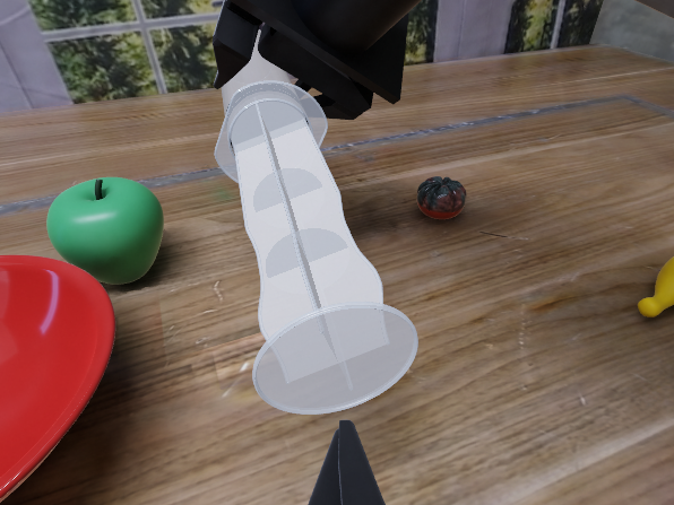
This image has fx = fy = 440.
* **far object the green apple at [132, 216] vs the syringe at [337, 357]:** The green apple
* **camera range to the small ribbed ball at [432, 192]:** 14 inches
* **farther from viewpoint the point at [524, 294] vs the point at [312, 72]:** The point at [524, 294]
